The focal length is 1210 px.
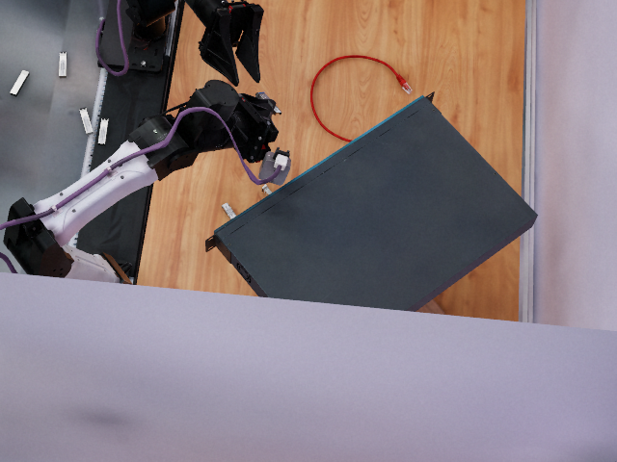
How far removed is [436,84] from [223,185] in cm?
48.7

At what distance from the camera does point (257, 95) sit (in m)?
2.02

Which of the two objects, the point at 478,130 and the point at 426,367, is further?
the point at 478,130

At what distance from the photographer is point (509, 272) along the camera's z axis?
2.28 metres

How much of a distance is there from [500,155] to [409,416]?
958 millimetres

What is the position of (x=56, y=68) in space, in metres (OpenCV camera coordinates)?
(-0.500, -0.322, 2.406)

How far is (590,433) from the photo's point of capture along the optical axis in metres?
1.55

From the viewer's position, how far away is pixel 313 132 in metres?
2.38

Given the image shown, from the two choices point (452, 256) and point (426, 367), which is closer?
point (426, 367)

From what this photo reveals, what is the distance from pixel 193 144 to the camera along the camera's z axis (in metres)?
1.83

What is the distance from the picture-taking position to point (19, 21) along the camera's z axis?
244.9 centimetres

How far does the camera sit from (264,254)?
191.3cm

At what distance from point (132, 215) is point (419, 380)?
99.6 cm

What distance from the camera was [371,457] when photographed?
1735mm

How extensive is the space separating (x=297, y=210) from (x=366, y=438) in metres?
0.45

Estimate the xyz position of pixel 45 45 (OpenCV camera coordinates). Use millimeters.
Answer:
(-526, -372, 2428)

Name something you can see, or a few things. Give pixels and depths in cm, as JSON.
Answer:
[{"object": "dark grey network switch", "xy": [370, 202], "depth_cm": 196.7}]

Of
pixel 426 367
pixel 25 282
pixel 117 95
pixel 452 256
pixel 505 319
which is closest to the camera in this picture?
pixel 25 282
